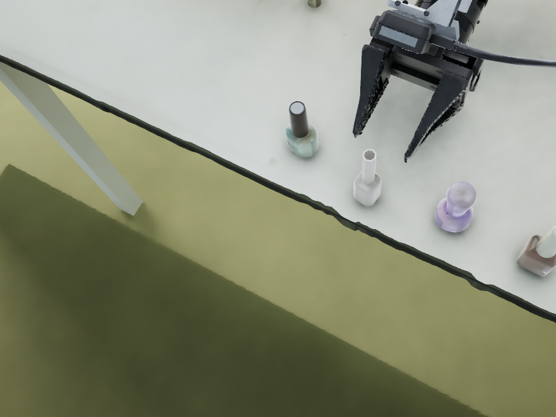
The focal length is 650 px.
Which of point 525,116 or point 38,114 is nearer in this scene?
point 525,116

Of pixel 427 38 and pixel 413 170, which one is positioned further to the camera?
pixel 413 170

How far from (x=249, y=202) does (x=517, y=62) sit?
38.47 inches

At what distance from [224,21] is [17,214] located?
3.199 ft

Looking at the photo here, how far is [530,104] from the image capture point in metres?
0.65

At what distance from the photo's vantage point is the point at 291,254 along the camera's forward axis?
1396 millimetres

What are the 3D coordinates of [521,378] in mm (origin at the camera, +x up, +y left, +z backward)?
(-330, -472, -1259)

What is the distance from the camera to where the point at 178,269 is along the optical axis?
4.629 ft

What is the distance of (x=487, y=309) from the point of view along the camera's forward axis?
51.67 inches

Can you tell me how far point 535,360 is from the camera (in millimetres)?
1268

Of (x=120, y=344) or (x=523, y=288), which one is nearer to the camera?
(x=523, y=288)

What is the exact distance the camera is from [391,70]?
618 millimetres

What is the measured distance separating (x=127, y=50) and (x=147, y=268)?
2.516 feet

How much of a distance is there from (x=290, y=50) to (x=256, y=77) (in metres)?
0.05

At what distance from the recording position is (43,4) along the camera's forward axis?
0.77 meters

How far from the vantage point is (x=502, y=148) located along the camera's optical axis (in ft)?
2.10

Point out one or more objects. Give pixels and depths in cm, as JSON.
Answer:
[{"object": "green nail polish bottle", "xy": [308, 141], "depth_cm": 63.0}, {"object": "brown nail polish bottle", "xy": [537, 262], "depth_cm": 56.7}, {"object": "purple nail polish bottle", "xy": [439, 216], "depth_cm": 60.0}]

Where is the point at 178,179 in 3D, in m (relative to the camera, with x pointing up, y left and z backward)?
(0.067, 0.230, -1.489)
